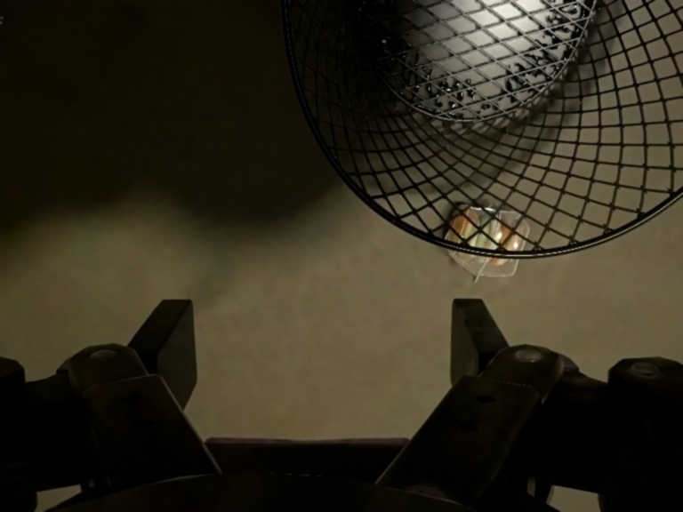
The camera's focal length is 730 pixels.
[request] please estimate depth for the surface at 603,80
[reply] 35.4 centimetres
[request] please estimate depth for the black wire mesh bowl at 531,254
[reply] 27.5 centimetres
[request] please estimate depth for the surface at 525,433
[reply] 10.0 centimetres
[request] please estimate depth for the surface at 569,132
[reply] 36.4 centimetres
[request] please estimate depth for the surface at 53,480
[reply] 12.7 centimetres
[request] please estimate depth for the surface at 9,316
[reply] 39.8 centimetres
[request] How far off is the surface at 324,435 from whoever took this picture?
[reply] 43.0 centimetres
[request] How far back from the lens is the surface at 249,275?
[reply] 39.1 centimetres
